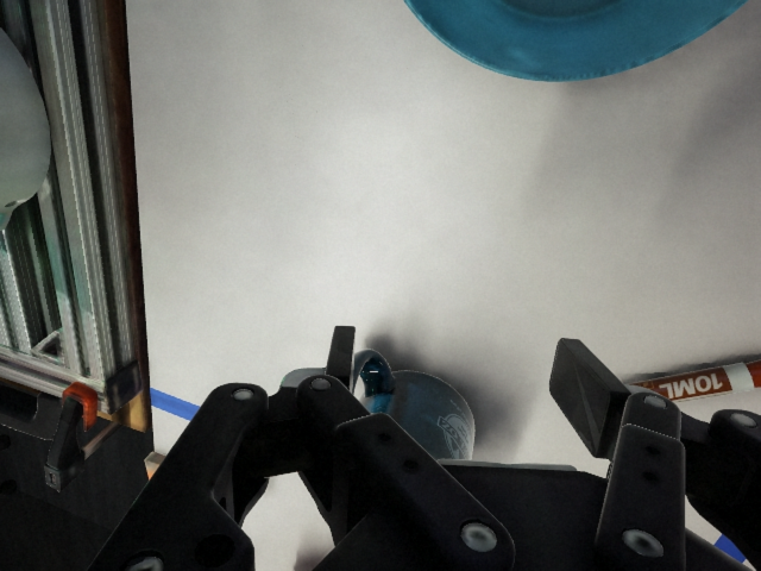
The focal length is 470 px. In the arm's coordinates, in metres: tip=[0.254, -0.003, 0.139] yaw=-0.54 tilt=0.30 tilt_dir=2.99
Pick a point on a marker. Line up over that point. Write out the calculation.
Marker: at (717, 378)
Where the gripper would land: (487, 227)
Offset right in the picture ≈ 0.152 m
Offset up in the picture ≈ -0.070 m
Picture right, in the arm's axes = (cos(yaw), sin(yaw)) = (cos(-0.54), sin(-0.54)) = (0.858, -0.514)
Picture up, in the arm's axes = (-sin(yaw), cos(yaw)) = (0.514, 0.858)
Move = offset right * picture right + offset up * picture up = 0.152 * (0.858, -0.514) + (-0.070) * (0.514, 0.858) = (0.094, -0.138) m
Target = tip + move = (0.254, -0.003) + (0.094, -0.138) = (0.348, -0.141) m
Length of the move = sqrt(0.094^2 + (-0.138)^2) = 0.167 m
Lined up to begin with (within 0.02 m)? 0.167 >= 0.02, so no
